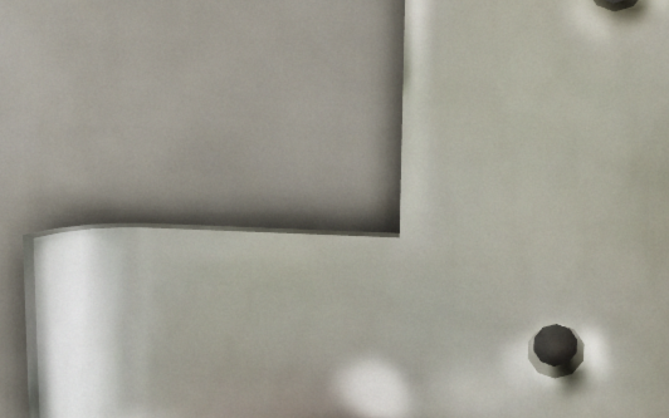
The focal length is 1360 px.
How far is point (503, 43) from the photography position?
0.303 feet

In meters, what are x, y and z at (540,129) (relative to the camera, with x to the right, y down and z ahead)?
(0.014, -0.005, 0.093)

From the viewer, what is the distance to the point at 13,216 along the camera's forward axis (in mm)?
102

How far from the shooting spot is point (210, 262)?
0.099 meters

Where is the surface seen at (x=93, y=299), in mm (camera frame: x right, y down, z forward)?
(-17, 6, 100)

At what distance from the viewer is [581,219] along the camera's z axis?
0.311 ft

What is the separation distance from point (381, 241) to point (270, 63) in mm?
15

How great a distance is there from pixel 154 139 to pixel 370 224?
0.017 meters

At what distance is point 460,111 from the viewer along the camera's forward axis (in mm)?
94

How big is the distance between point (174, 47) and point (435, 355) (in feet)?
0.096

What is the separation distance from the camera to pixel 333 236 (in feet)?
0.319

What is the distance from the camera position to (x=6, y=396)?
106mm

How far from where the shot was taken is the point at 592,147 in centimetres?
9.3

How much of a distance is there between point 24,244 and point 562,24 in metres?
0.040

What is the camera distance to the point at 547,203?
95 mm

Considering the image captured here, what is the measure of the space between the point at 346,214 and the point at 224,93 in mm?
12

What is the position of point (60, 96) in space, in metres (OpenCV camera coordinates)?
(-0.020, -0.008, 0.099)

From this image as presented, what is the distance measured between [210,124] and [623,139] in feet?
0.097
